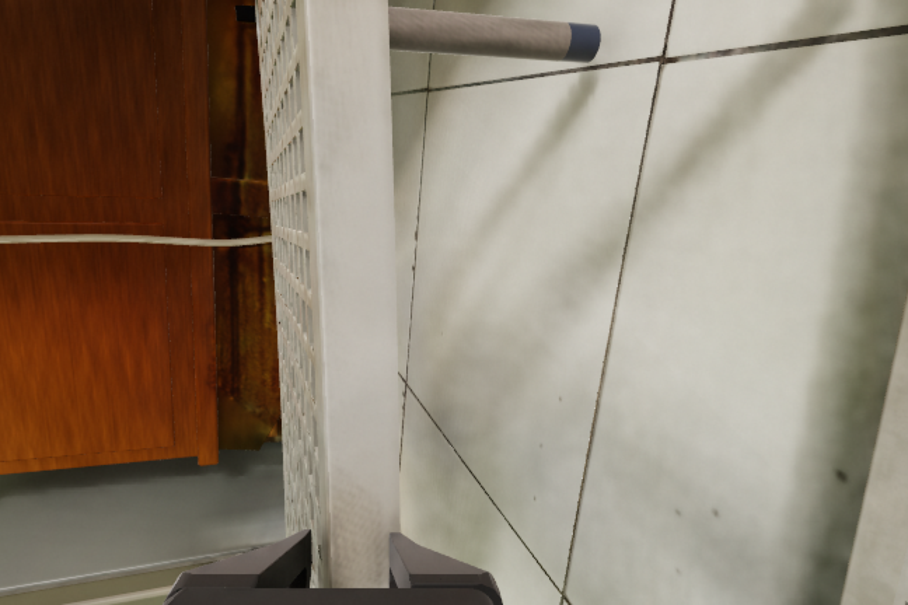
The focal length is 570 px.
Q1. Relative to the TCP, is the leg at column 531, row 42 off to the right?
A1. yes

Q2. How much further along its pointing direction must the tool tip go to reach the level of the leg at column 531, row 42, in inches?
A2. 7.5 in

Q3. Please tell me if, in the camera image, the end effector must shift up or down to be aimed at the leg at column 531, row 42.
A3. up

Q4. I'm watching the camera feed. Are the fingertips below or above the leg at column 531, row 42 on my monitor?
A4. below

